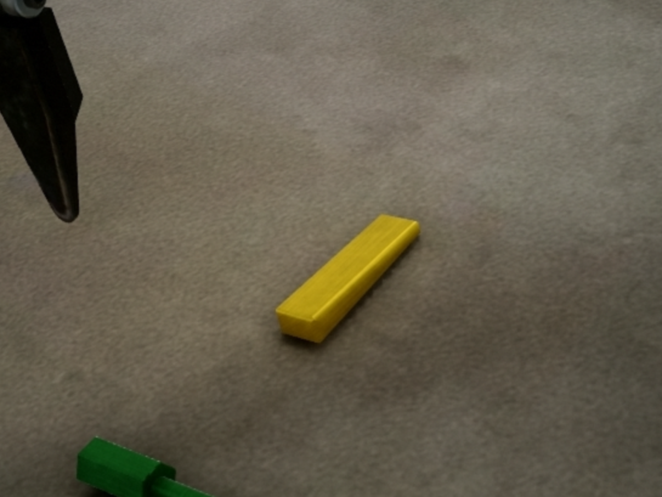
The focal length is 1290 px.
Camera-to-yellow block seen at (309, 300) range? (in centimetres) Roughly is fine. 43 cm.
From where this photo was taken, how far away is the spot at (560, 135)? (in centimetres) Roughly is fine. 50 cm.
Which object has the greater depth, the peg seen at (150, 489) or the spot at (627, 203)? The spot at (627, 203).
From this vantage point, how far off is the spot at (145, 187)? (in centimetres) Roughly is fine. 54 cm.
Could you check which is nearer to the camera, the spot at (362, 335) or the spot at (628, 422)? The spot at (628, 422).
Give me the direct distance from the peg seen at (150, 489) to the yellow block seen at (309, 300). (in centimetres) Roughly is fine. 9 cm.
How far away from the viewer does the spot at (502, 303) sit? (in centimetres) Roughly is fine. 42 cm.
